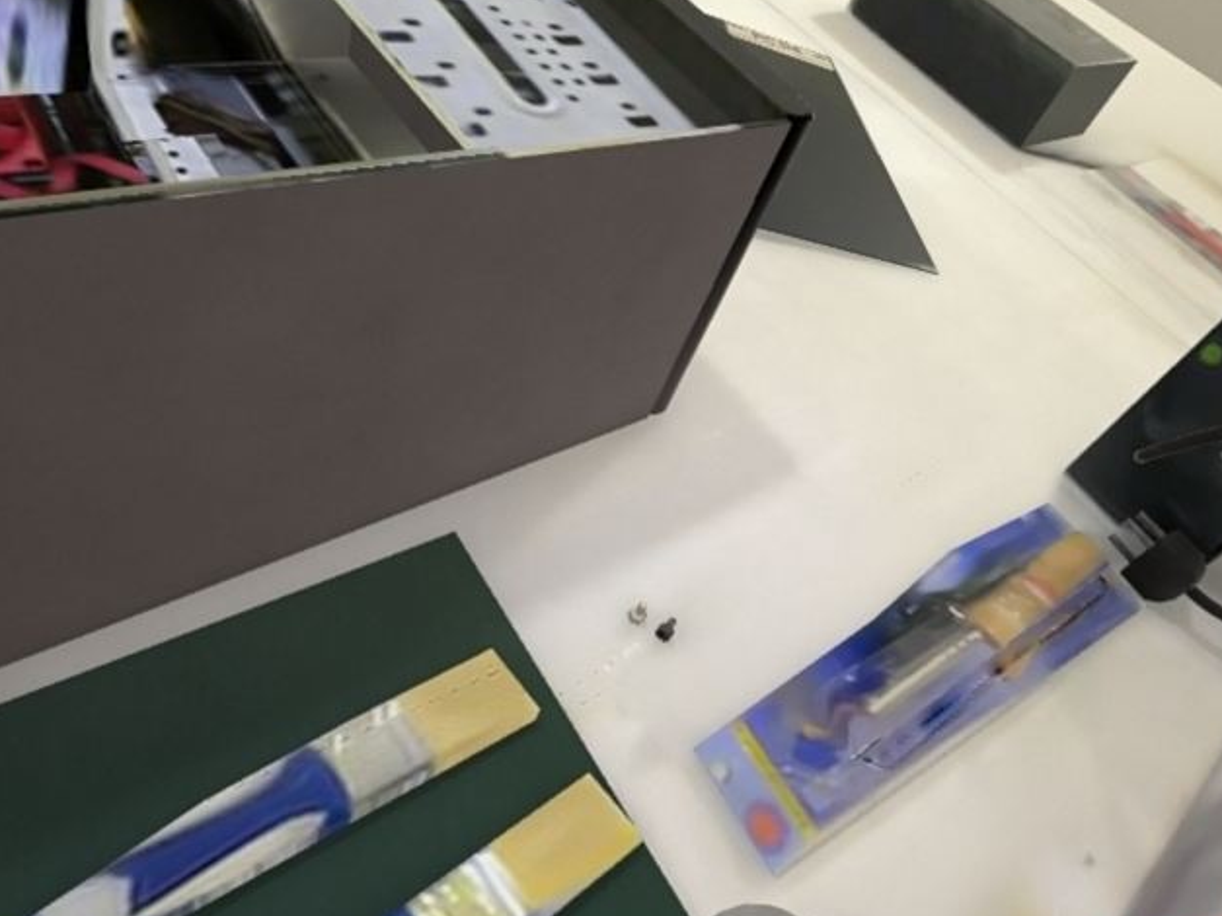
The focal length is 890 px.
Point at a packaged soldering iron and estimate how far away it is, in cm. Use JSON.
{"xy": [1004, 634], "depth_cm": 41.6}
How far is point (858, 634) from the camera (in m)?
0.41
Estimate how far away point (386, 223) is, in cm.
24.8
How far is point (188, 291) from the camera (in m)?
0.22
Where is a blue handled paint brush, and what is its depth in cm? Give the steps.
Position in the image: (334, 772)
Edges: (220, 792), (264, 871)
Size in the image = sqrt((264 - 220)^2 + (871 - 792)^2) = 90 px
Actual size ≈ 2.7 cm
Distance from the camera = focal length * actual size / size in the image = 890 * 2.7 / 90 = 26.7 cm
